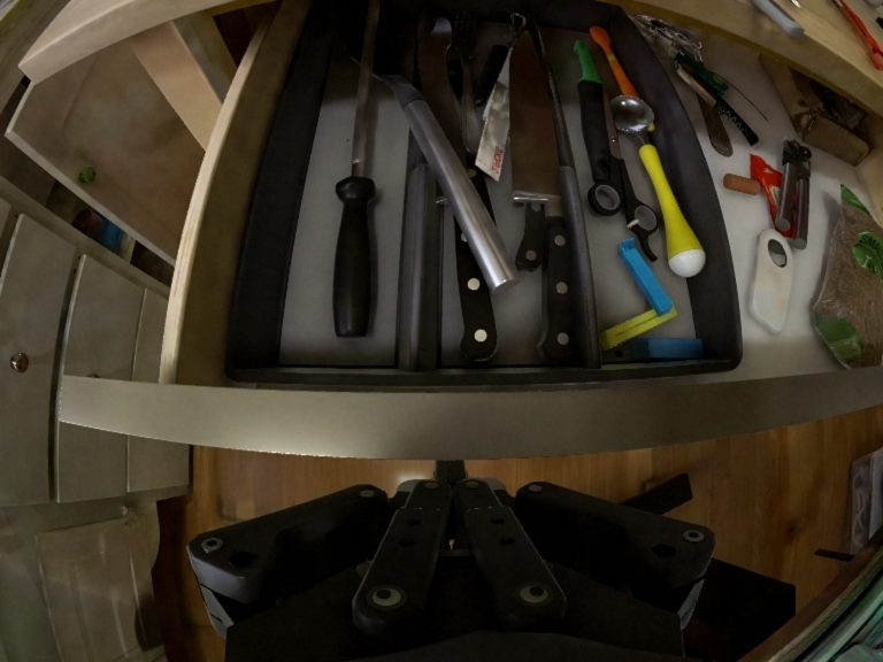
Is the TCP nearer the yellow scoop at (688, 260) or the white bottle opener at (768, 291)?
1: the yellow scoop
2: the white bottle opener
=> 1
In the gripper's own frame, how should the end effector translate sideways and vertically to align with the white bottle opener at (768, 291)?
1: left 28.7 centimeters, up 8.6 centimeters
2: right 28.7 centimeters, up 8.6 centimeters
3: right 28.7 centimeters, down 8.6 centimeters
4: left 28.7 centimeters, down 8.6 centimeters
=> 2
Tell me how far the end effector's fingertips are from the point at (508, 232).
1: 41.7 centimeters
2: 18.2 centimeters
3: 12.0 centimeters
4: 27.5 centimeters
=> 2
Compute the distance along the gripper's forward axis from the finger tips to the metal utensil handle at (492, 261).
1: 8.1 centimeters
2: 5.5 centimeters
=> 1
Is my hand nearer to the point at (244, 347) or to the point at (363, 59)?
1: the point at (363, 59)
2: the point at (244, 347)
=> 2
